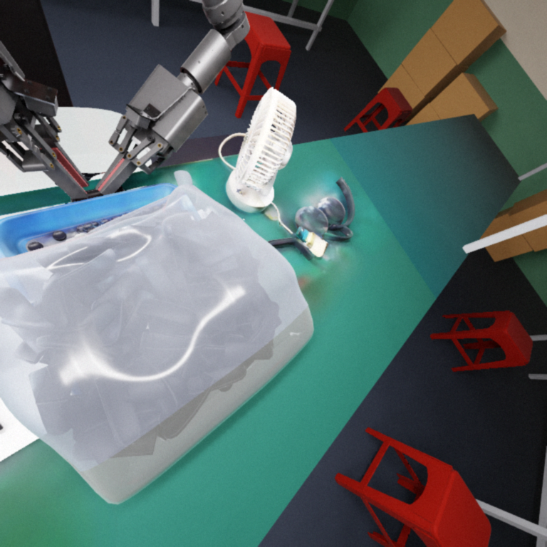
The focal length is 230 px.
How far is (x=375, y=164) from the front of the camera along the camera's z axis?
0.901m

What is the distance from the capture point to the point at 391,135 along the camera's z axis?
1052 mm

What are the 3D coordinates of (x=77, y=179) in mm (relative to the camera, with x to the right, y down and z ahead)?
(-309, -149, 364)

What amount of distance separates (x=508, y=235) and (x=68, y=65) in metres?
2.288

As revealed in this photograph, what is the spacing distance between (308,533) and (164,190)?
149.6cm

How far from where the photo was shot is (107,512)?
29.6 centimetres

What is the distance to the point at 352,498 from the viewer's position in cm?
116.8

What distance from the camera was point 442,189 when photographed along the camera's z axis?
110.6 cm

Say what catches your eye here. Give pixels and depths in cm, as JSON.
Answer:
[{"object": "white desk fan", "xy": [243, 179], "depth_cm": 42.5}, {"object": "headphones", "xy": [309, 219], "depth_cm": 59.2}, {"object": "bent black tube", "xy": [297, 243], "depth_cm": 56.6}]

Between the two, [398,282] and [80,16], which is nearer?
[398,282]

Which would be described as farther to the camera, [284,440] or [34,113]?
[284,440]

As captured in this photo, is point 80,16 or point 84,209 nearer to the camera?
point 84,209

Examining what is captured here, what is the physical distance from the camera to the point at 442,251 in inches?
35.67

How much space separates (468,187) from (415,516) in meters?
1.539

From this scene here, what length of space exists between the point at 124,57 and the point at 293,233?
1826 millimetres

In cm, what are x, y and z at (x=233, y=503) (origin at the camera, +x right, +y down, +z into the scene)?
(-6.2, 35.5, 35.6)

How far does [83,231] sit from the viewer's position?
0.380 m

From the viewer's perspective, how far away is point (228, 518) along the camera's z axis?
1.138 feet
